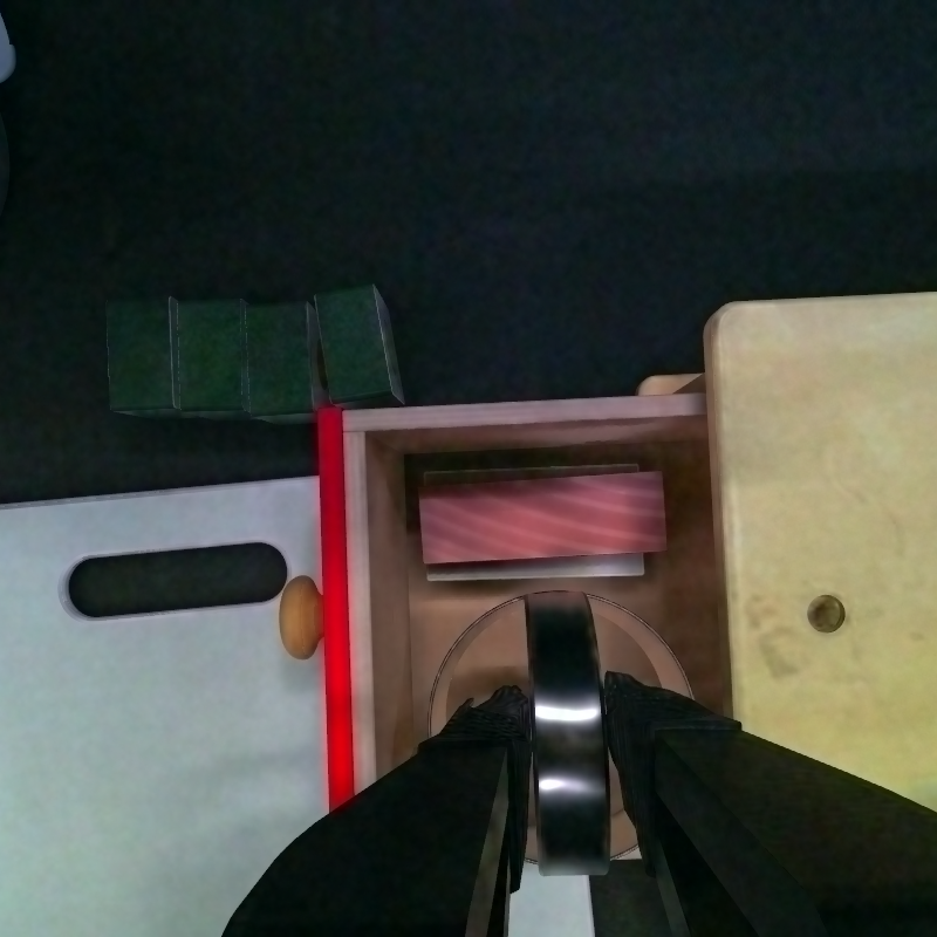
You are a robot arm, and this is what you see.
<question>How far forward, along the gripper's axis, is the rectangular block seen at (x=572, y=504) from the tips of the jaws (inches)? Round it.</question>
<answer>approximately 5 in</answer>
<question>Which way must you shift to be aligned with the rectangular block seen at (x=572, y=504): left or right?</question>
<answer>right</answer>
